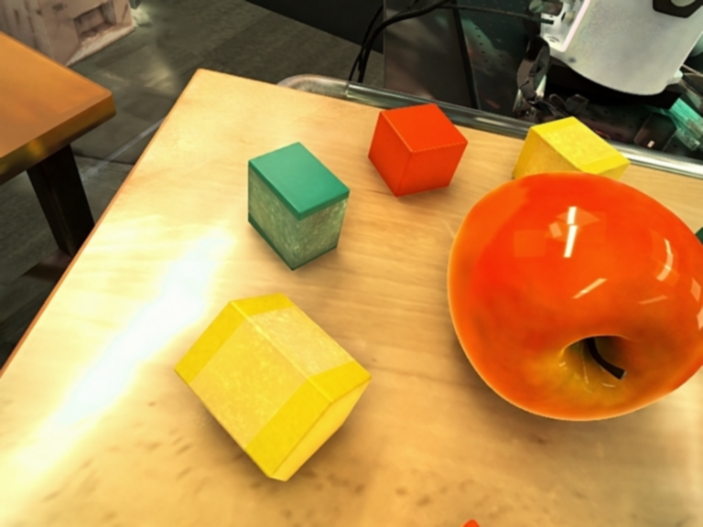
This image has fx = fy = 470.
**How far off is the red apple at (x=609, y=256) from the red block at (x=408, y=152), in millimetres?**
109 mm

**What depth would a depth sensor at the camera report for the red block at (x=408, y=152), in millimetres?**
209 mm

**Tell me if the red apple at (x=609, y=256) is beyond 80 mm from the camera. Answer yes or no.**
Yes

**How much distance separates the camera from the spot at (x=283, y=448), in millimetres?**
118 mm

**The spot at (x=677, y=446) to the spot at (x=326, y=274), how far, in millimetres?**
144 mm

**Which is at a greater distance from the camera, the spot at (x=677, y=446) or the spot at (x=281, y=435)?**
The spot at (x=677, y=446)

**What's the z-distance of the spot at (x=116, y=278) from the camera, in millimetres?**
173 mm

